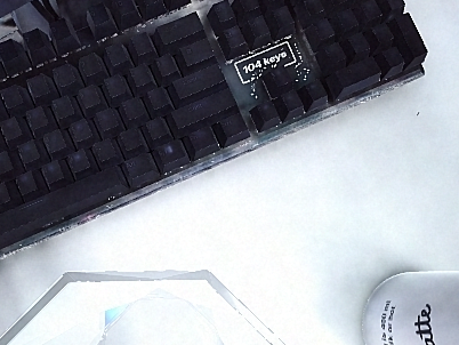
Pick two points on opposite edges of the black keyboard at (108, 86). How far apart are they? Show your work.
Real size: about 13.1 cm
Opposite edges: (84, 27), (152, 193)
Size in the image = sqrt((152 - 84)^2 + (193 - 27)^2) = 179 px
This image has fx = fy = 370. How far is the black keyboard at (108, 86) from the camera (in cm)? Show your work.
Distance = focal length * real size / size in the image = 370 * 13.1 / 179 = 27.1 cm
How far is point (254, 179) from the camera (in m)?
0.29
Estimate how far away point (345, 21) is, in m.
0.27
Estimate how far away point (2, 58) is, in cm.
25.0
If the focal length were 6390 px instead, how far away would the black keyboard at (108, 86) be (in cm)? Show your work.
Distance = focal length * real size / size in the image = 6390 * 13.1 / 179 = 467.6 cm
